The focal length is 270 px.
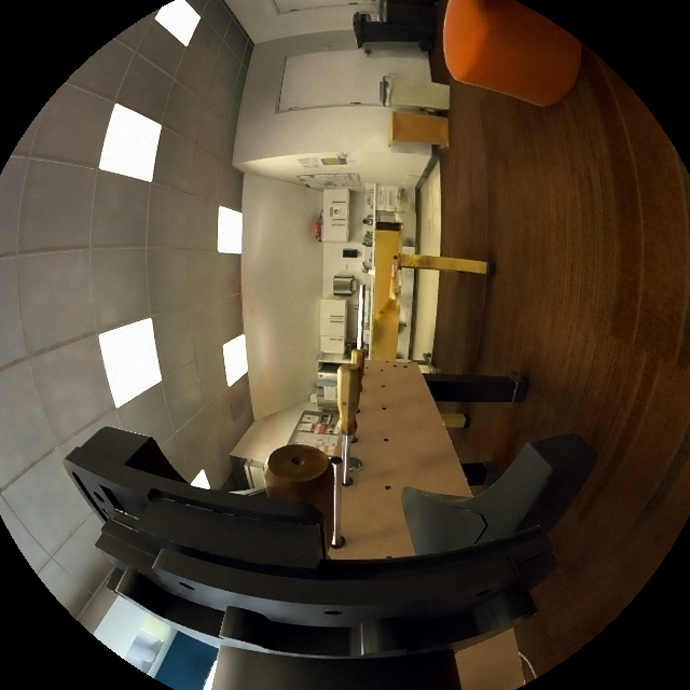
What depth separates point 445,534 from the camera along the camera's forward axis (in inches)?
3.01

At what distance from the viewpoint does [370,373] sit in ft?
3.513

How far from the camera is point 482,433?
151.2 cm

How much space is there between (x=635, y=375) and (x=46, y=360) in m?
2.702

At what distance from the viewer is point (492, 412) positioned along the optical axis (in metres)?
1.416

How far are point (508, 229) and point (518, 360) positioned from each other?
746 mm

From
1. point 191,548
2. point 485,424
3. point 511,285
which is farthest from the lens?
point 485,424

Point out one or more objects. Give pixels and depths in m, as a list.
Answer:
- foosball stick [347,388]: 0.408 m

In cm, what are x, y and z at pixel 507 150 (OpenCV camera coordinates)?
(93.8, -112.5, 103.5)

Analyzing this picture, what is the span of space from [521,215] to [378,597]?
1.548 metres

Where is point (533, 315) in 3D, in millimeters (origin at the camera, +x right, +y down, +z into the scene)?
(890, -140, 1031)

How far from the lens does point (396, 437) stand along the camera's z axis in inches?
25.24

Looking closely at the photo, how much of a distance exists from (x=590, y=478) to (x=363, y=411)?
2.730 feet

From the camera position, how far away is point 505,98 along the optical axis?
85.6 centimetres

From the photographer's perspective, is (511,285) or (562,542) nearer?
(562,542)

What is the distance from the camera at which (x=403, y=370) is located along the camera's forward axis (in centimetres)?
111.4

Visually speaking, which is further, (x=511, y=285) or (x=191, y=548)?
(x=511, y=285)

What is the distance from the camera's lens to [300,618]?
22mm
